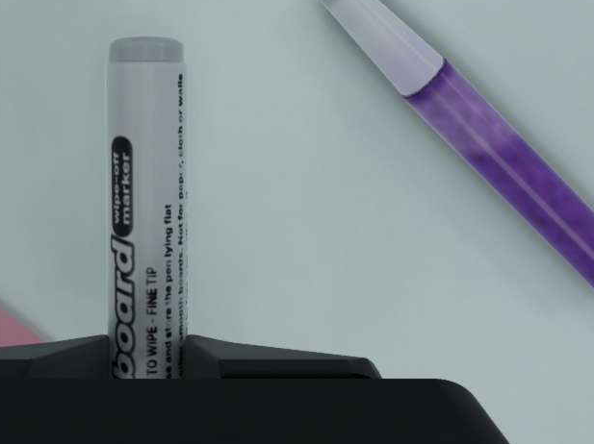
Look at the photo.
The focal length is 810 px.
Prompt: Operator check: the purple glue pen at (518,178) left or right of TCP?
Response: Pretty sure it's right.

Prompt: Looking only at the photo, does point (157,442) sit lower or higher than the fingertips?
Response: In the photo, point (157,442) appears lower than the fingertips.

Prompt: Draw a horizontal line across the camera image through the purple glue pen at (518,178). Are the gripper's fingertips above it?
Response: No.

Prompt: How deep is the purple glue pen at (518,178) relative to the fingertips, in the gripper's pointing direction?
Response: About 58 mm.

